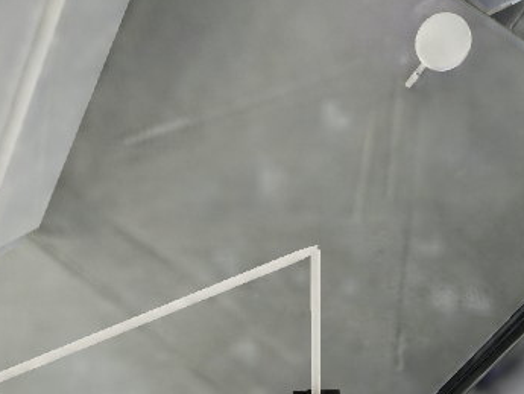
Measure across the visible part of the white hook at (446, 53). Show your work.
True span ≈ 2.9 cm
Endpoints: (416, 46), (464, 57)
Span in the image = sqrt((464 - 416)^2 + (57 - 46)^2) = 49 px
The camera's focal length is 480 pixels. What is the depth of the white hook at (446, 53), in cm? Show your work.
Distance from the camera = focal length * true span / span in the image = 480 * 2.9 / 49 = 28.4 cm
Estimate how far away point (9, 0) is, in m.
0.212
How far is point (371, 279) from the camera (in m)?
0.353
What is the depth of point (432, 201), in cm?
32.4
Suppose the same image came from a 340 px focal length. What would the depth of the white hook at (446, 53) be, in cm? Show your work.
Distance from the camera = focal length * true span / span in the image = 340 * 2.9 / 49 = 20.1 cm
